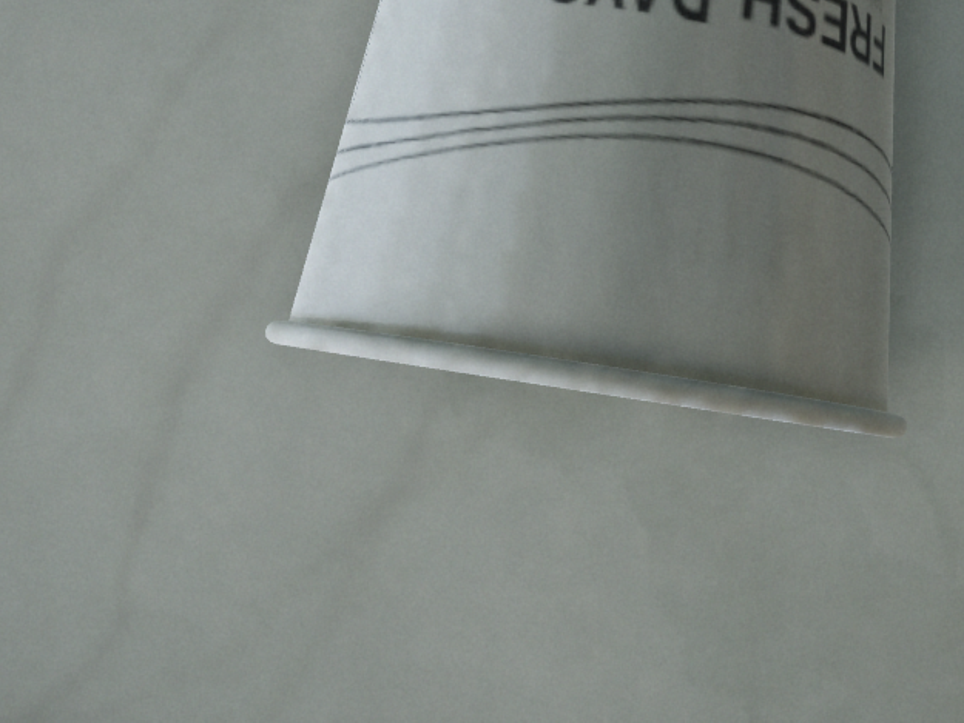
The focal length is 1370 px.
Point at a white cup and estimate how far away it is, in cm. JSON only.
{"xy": [519, 151], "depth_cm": 13.3}
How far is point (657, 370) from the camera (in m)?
0.13
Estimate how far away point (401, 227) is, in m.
0.14
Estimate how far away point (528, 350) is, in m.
0.13
